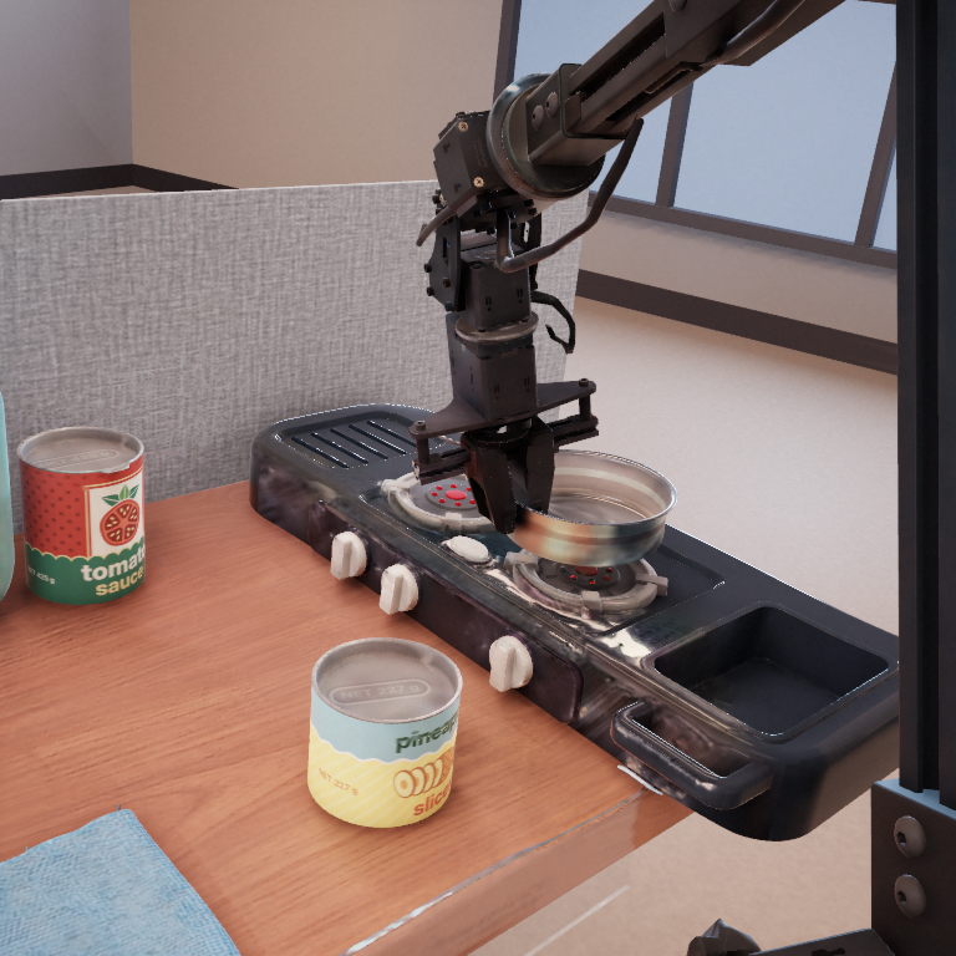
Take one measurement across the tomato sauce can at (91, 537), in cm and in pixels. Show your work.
True span ≈ 6.3 cm
Endpoints: (23, 539), (144, 536)
Span in the image = √((144 − 23)² + (539 − 536)²) = 121 px
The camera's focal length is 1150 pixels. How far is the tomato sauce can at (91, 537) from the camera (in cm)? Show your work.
Depth = focal length × true span / span in the image = 1150 × 6.3 / 121 = 59.9 cm
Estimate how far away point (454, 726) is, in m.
0.50
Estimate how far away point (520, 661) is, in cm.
57.7
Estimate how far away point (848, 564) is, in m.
2.44
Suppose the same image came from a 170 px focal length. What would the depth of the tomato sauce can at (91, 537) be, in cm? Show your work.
Depth = focal length × true span / span in the image = 170 × 6.3 / 121 = 8.9 cm
